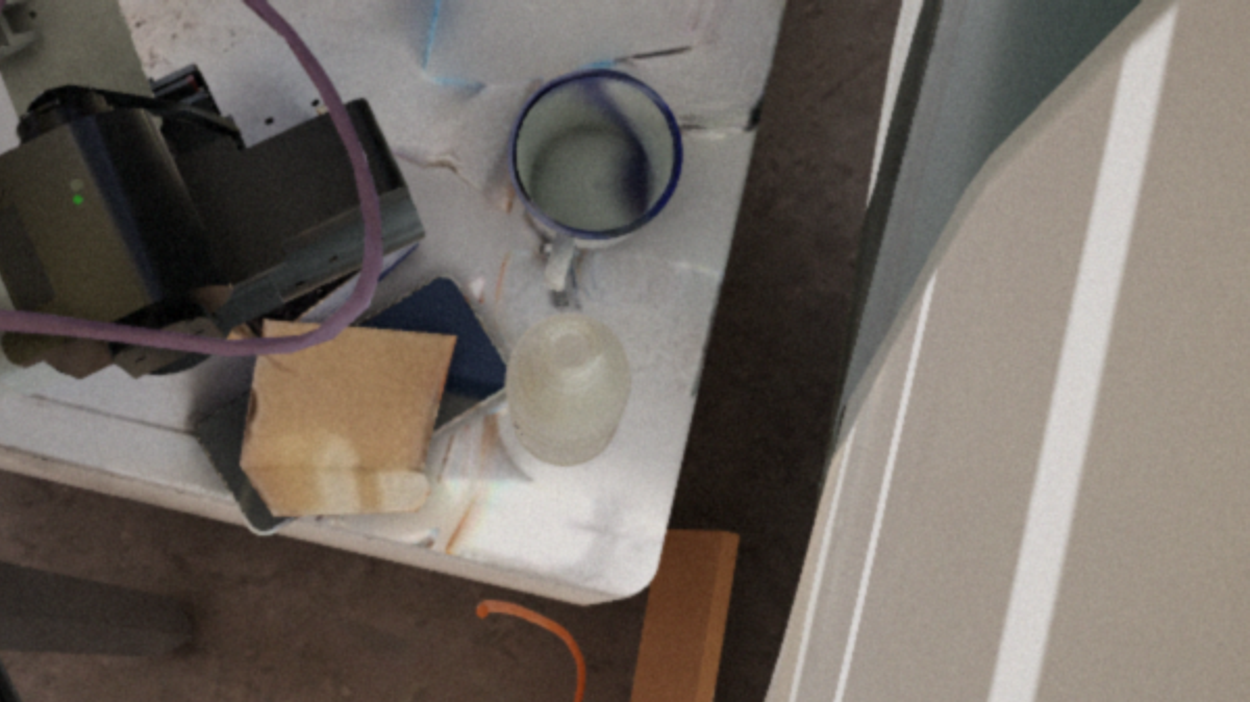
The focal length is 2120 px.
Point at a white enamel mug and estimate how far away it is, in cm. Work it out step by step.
Position in the image: (569, 159)
Edges: (526, 208), (664, 100)
Size in the image = √((664 − 526)² + (208 − 100)²) = 175 px
Actual size ≈ 9.1 cm
Depth = focal length × actual size / size in the image = 2120 × 9.1 / 175 = 110.2 cm
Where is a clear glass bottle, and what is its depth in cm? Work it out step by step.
Position in the image: (571, 373)
Edges: (506, 389), (631, 389)
Size in the image = 631 − 506 = 125 px
Actual size ≈ 5.8 cm
Depth = focal length × actual size / size in the image = 2120 × 5.8 / 125 = 98.4 cm
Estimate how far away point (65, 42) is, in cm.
81.6
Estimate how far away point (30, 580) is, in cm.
143.3
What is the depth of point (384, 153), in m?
0.743
